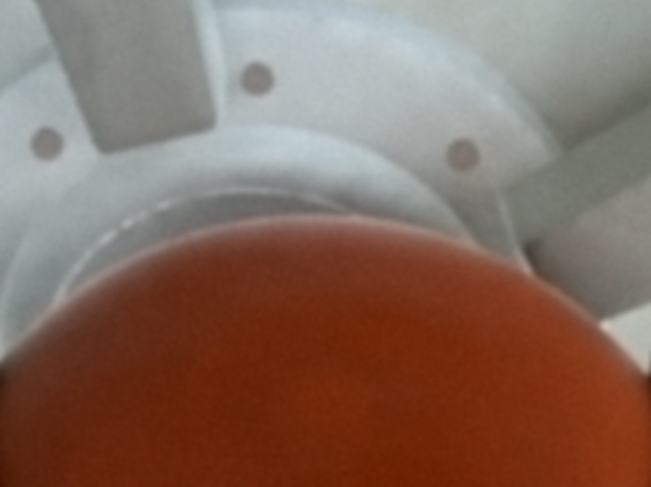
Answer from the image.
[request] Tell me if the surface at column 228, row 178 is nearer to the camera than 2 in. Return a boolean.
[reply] False
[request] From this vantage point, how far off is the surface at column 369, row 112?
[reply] 4.3 in
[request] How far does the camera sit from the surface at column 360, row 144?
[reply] 4.3 in
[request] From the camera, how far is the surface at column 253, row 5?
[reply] 4.2 in
